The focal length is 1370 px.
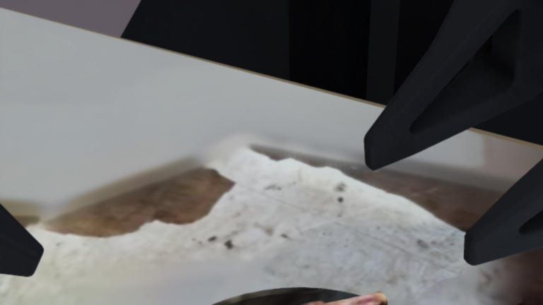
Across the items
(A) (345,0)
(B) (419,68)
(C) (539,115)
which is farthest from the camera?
(C) (539,115)

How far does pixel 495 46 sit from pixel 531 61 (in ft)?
0.039

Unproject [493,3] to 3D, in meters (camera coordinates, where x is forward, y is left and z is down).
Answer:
(0.386, -0.062, -0.042)

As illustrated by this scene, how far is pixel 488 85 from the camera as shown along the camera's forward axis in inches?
16.67

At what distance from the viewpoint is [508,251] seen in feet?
1.238

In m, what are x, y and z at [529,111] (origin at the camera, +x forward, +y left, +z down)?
(1.369, -0.258, -0.041)

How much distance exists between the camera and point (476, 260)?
0.372m

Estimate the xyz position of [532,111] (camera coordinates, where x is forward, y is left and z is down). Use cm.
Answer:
(136.9, -26.0, -4.1)

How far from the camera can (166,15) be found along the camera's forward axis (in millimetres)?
1463

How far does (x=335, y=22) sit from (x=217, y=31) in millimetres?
330

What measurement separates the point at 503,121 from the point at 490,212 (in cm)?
101.2

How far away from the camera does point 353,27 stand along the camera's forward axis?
3.828 ft

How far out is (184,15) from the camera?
1.462 m

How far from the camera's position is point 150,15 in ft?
4.803

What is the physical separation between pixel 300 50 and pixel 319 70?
26mm

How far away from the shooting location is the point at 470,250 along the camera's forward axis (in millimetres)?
368

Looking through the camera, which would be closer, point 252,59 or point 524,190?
point 524,190

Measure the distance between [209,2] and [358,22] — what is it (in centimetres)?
32.4

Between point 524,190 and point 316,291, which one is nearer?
point 524,190

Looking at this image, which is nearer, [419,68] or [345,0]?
[419,68]

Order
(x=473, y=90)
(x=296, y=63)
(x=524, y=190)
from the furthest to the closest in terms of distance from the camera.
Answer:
(x=296, y=63) > (x=473, y=90) > (x=524, y=190)

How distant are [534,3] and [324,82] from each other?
2.624 ft

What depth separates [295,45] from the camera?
1.174 m
